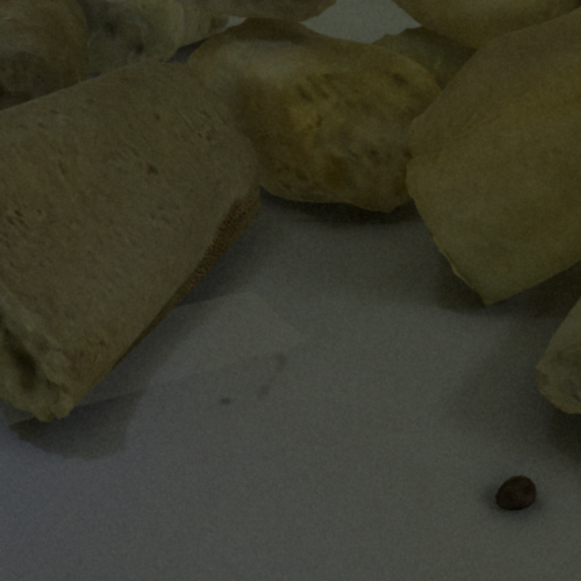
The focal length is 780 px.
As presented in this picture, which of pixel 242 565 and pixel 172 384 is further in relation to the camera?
pixel 172 384

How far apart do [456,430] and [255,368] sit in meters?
0.066

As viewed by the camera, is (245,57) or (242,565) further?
(245,57)

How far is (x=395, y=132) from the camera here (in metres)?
0.327

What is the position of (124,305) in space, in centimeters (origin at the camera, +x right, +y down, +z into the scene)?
(-4.9, 0.5, 23.0)

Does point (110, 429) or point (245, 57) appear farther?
point (245, 57)

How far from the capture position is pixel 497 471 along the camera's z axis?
0.218 metres

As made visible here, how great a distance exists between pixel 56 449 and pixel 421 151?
6.23 inches

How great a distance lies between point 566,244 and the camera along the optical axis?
272 mm

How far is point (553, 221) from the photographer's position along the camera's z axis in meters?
0.263

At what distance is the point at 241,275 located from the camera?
0.298 m

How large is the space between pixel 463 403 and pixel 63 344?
122 mm

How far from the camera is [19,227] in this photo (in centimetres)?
21.7

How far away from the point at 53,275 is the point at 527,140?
0.495ft

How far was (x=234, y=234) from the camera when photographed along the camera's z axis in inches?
11.80

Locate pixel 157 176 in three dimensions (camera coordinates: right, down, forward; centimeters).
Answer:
(-4.4, -3.8, 26.2)

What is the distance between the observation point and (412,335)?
27.2cm
